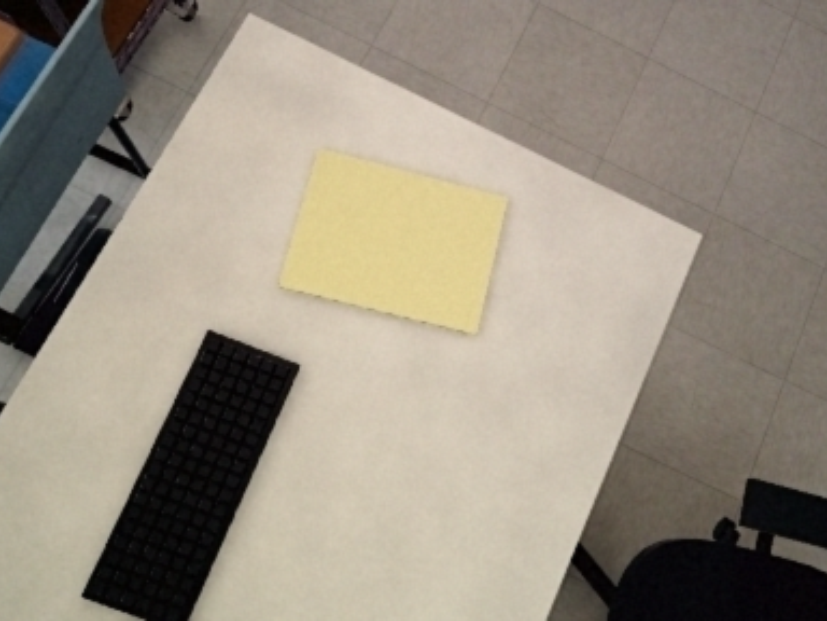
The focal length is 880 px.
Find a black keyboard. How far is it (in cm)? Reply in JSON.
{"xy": [220, 458], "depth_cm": 113.9}
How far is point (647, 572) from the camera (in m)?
1.45
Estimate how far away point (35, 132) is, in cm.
126.3
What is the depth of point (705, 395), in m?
2.04
